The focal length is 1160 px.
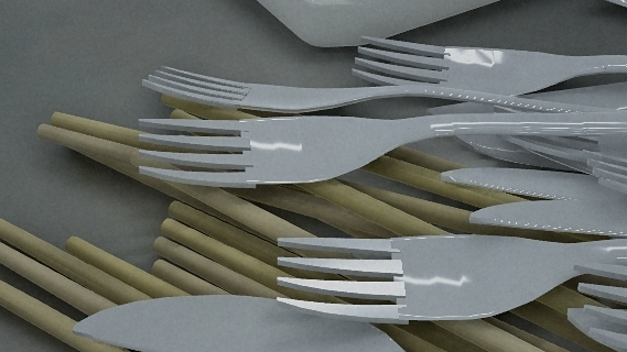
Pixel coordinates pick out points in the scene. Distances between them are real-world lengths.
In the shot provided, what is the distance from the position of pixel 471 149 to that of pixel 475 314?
0.261 feet

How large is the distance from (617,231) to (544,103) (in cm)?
6.6

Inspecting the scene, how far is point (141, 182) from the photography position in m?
0.303

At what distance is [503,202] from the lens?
10.83 inches

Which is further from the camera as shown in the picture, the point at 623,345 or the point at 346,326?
the point at 346,326

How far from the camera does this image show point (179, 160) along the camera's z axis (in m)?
0.277

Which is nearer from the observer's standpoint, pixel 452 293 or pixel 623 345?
pixel 623 345

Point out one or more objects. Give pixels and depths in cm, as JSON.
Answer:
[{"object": "white fork", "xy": [417, 286], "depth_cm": 24.9}, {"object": "tan chopstick", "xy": [125, 290], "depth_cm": 26.3}]

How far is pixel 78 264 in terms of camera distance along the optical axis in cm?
27.1

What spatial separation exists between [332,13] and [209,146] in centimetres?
8.2

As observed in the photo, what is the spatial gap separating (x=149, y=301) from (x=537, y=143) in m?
0.104

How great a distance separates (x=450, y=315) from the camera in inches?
9.44

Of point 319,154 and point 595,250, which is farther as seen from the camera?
point 319,154

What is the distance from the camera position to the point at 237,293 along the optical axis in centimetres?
26.4

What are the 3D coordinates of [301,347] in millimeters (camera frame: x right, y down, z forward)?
(-3, 36, 241)

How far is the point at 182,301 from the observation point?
0.253 m

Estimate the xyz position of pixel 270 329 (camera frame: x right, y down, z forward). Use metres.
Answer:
(-0.009, 0.033, 0.246)

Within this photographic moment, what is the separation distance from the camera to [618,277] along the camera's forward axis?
0.238 m
